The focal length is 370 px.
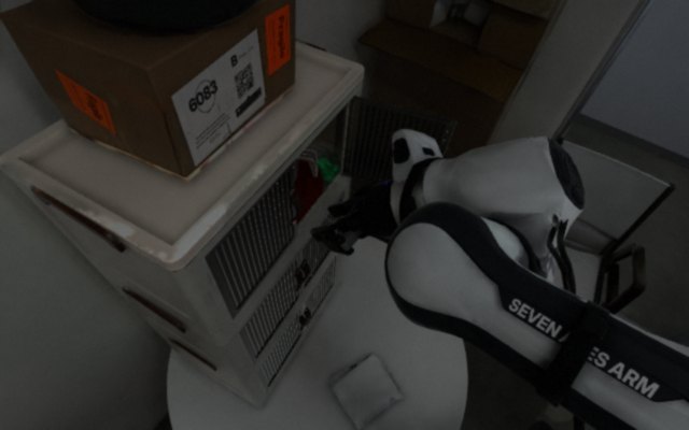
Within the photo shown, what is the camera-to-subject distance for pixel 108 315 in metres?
1.00

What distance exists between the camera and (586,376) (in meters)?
0.21

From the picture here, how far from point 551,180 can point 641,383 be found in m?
0.17

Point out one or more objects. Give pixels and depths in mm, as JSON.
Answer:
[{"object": "white folded cloth", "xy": [375, 391], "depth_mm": 1078}, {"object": "open carton", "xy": [490, 66], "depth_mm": 1164}]

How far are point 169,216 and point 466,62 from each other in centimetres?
104.9

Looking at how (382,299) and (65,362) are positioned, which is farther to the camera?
(382,299)

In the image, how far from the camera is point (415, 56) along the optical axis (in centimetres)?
118.6

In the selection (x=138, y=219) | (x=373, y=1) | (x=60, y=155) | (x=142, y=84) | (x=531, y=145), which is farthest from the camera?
(x=373, y=1)

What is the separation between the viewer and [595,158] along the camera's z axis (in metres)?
1.54

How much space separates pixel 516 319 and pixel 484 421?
6.002 ft

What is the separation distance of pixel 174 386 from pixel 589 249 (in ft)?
6.00

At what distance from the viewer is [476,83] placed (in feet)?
3.70

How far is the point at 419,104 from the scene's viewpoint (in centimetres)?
151.4

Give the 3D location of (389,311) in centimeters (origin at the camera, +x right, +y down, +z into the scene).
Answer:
(15.0, 32.3, 124.9)

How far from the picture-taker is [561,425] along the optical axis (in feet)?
5.73

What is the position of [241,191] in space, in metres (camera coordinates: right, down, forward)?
(-0.129, -0.029, 0.467)

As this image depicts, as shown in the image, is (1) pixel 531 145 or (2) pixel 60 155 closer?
(1) pixel 531 145

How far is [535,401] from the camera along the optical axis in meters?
1.80
